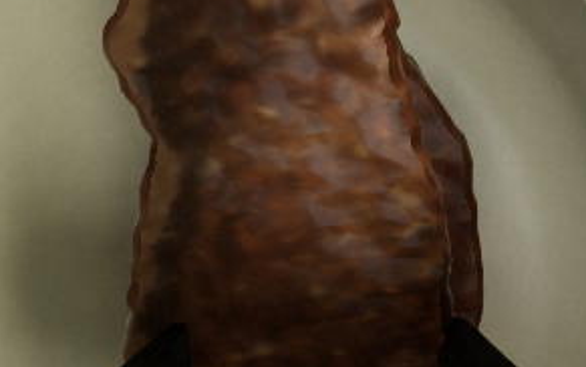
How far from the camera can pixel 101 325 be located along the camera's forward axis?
0.151 m

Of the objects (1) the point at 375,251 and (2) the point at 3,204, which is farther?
(2) the point at 3,204

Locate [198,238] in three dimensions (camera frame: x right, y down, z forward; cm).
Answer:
(-1.6, 0.9, 10.6)

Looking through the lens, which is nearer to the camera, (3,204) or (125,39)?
(125,39)

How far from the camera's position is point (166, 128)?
98mm

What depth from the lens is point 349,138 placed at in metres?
0.097

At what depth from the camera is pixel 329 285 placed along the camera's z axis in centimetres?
10.6

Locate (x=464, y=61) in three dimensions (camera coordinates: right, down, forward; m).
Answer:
(0.037, -0.026, 0.123)

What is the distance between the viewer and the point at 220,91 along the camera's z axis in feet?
0.313

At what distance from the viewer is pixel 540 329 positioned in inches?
5.64

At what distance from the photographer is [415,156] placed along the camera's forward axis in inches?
3.81

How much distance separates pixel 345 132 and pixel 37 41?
7.5cm

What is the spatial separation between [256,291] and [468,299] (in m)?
0.047

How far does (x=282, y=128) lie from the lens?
0.097 meters

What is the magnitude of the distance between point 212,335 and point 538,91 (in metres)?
0.081

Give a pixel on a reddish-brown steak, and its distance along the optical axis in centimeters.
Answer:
[258,190], 10.2 centimeters

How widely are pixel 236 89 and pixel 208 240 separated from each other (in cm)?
2.8
